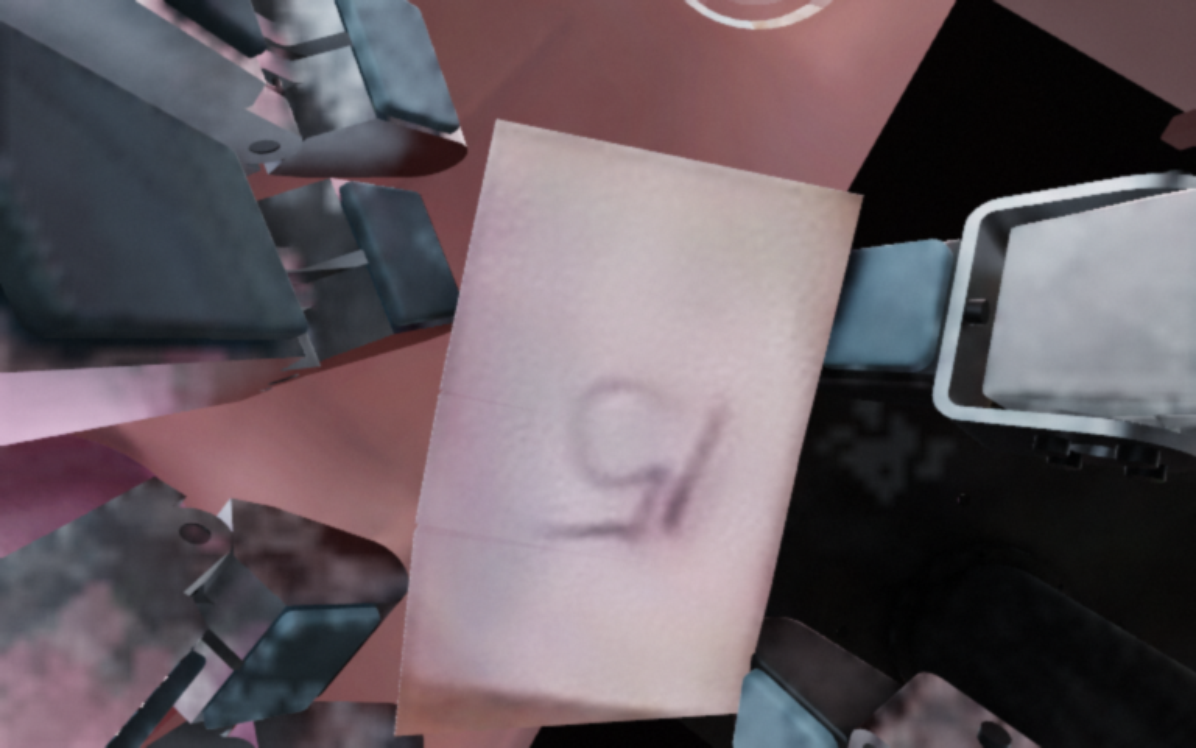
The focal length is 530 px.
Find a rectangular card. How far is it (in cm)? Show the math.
Pixel: (657, 323)
Edge pixels: (561, 724), (679, 157)
Size in the image = √((679 - 561)² + (724 - 157)²) = 579 px
True size ≈ 10.6 cm
Distance = focal length × true size / size in the image = 530 × 10.6 / 579 = 9.7 cm
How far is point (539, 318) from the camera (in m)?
0.089
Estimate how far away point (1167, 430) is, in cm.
6.2
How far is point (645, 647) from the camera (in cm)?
10.0
